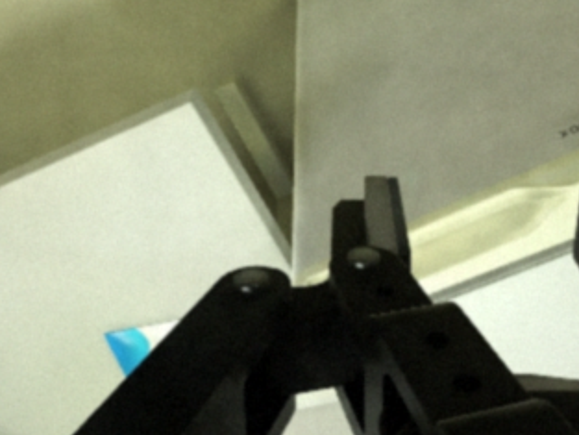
### So how far is the spot at x=200, y=230 from the spot at x=346, y=430?
Options: 26.5cm | 17.0cm
26.5cm

### Depth of the spot at x=58, y=413 from the viewer?
Options: 71.0cm | 114.5cm | 184.8cm
71.0cm

### Which one is closer to the lens, the spot at x=300, y=119 or the spot at x=200, y=230, in this image?
Options: the spot at x=200, y=230 | the spot at x=300, y=119
the spot at x=200, y=230

### I'd like the distance from the camera to the spot at x=418, y=134.
Options: 554.3cm | 123.1cm | 58.0cm | 261.2cm
58.0cm

### For this image, is the camera closer to the spot at x=28, y=145 or not, when compared with the spot at x=346, y=430?
Options: Yes | No
No

### Estimate the distance from the camera to the spot at x=47, y=387.
Options: 113.7cm | 42.2cm | 25.7cm | 69.2cm
69.2cm

